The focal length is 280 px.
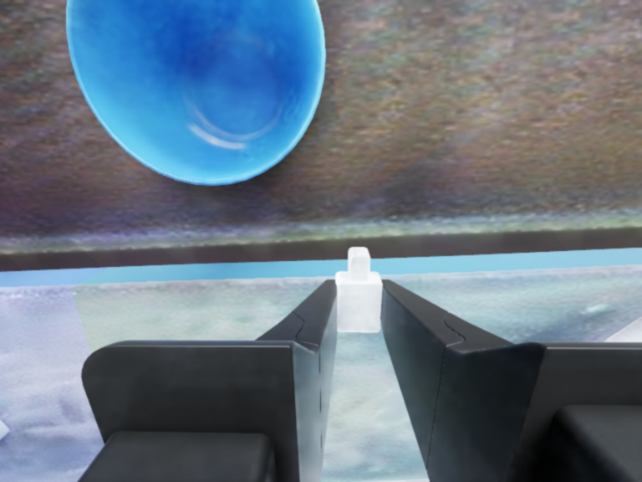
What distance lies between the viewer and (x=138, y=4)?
11.0 centimetres

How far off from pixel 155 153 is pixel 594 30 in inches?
8.55

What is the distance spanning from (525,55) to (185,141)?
0.579 feet

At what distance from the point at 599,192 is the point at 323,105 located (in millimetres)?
167

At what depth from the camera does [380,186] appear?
159 mm

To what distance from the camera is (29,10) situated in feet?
0.447

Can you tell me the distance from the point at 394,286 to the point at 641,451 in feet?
0.220

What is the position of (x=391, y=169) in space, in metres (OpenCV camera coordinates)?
(0.040, -0.040, 0.157)

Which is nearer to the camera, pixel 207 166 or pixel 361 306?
pixel 361 306

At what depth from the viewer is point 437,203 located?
16.2cm

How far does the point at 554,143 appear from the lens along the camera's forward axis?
153mm

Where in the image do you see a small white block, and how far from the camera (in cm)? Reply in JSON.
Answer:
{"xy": [351, 301], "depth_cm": 10.2}

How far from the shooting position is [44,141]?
15.3cm

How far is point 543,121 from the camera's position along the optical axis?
0.150 metres

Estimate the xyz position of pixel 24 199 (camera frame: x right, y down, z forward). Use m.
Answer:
(-0.173, -0.024, 0.161)

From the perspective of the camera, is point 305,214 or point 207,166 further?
point 305,214

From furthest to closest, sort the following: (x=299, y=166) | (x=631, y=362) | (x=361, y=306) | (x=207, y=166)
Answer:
(x=299, y=166) > (x=207, y=166) > (x=361, y=306) > (x=631, y=362)

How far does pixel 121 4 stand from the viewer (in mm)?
105
